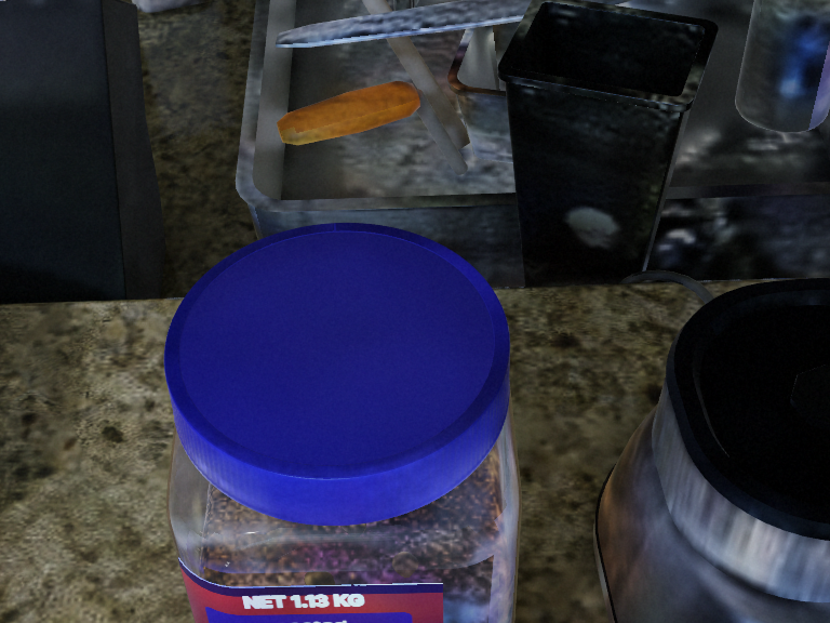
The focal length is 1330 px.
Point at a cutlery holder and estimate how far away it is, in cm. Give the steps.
Position in the image: (606, 197)
Edges: (509, 120), (673, 170)
Size in the image = √((673 - 509)² + (170 - 120)²) = 171 px
Real size ≈ 8.3 cm
Depth = focal length · real size / size in the image = 1330 · 8.3 / 171 = 64.6 cm
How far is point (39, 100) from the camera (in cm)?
73.9
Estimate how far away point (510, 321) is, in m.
0.671
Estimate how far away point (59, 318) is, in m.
0.701
